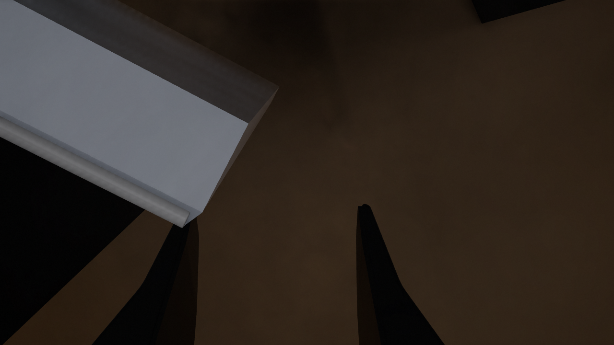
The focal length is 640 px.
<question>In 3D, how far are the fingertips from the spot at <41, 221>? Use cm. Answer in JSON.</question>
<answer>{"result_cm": 19.6}</answer>
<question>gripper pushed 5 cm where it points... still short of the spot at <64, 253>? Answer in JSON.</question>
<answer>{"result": true}</answer>
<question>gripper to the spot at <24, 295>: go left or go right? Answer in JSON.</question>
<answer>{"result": "left"}</answer>
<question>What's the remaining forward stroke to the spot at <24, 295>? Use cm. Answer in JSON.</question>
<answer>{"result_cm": 6.1}</answer>
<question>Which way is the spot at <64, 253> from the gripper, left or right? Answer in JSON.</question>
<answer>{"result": "left"}</answer>
